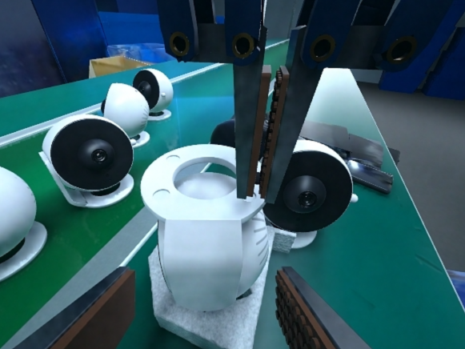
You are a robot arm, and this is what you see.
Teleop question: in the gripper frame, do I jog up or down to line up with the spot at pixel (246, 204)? Move the gripper up.
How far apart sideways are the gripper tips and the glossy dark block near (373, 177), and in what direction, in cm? It comes to 28.3 cm right.
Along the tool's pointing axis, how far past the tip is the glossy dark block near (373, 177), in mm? I'd say 264 mm.
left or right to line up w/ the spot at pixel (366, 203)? Confirmed: right.
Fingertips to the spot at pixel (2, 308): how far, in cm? 24.8 cm away.
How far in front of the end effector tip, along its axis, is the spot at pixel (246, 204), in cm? Roughly 2.7 cm ahead of the tips.
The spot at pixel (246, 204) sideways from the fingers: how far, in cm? Probably 2.2 cm right.
